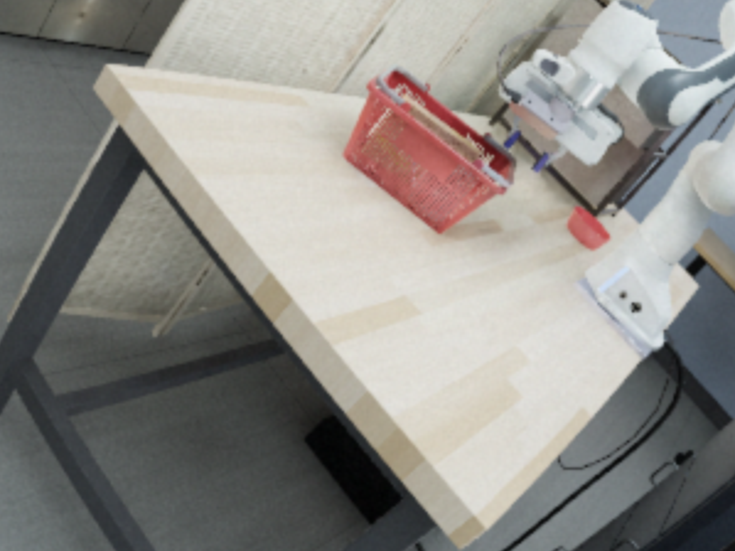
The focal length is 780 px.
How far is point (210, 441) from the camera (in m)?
1.690
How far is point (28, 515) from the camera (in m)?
1.266
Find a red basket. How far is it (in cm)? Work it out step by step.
Position in the image: (502, 166)
Edge pixels: (364, 103), (486, 201)
Size in pixels = √((486 − 364)² + (201 − 103)²) = 156 px
Actual size ≈ 24.6 cm
Distance from the camera = focal length × actual size / size in pixels = 780 × 24.6 / 156 = 123.0 cm
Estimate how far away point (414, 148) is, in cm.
121.0
